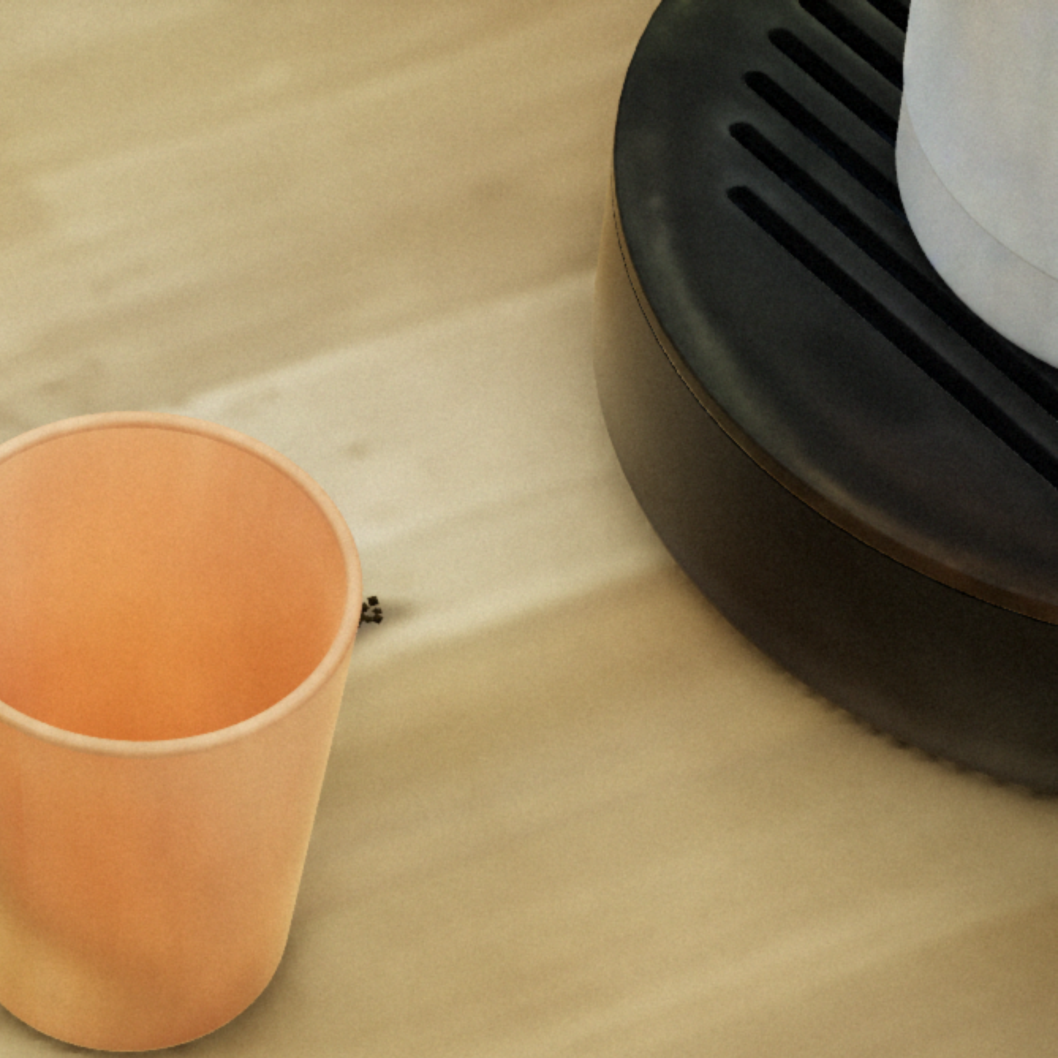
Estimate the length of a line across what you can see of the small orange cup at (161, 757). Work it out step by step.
True size ≈ 6.2 cm
Edge pixels: (111, 412), (203, 1035)
Size in pixels = √((203 - 111)² + (1035 - 412)²) = 630 px
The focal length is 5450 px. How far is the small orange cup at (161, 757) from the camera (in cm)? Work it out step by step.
Distance from the camera = focal length · true size / size in pixels = 5450 · 6.2 / 630 = 53.6 cm
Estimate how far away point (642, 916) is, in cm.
54.1
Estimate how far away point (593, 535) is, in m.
0.57
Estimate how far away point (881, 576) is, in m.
0.54
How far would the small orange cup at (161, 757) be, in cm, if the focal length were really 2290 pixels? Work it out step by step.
Distance from the camera = focal length · true size / size in pixels = 2290 · 6.2 / 630 = 22.5 cm
